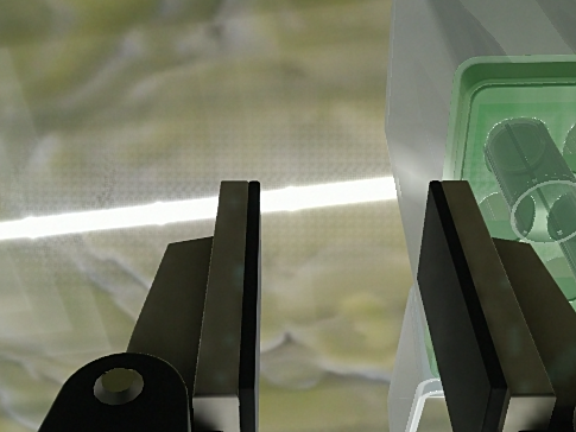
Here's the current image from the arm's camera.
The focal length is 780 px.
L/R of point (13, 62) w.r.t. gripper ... Left
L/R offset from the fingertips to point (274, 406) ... 1 cm left
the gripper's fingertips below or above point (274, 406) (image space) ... Above
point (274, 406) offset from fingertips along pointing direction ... 19 cm
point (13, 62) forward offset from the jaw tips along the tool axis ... 19 cm
